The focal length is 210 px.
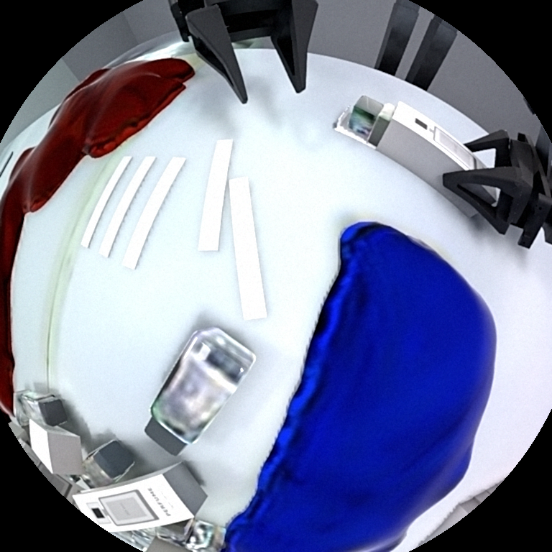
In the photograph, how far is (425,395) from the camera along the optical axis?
7.8cm

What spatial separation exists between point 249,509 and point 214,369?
16.5cm

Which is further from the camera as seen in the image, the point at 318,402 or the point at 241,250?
the point at 241,250

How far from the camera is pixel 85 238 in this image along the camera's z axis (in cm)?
15.7

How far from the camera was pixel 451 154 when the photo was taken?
11.5 cm

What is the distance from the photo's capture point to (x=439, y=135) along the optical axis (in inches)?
4.68

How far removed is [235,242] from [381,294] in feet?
0.341

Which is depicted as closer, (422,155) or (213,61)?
(213,61)

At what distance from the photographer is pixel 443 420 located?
69 mm

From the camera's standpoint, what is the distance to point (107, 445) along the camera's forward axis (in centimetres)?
10.6

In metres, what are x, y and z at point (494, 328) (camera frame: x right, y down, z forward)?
(0.147, 0.036, 0.084)

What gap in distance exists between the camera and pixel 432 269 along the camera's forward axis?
0.095 metres

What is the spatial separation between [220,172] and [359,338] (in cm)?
16.4

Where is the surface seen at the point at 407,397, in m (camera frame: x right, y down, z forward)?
(0.069, 0.063, 0.082)

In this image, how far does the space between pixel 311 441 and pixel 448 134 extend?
0.281 metres

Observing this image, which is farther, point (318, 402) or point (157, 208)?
point (157, 208)

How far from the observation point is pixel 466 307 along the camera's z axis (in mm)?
80
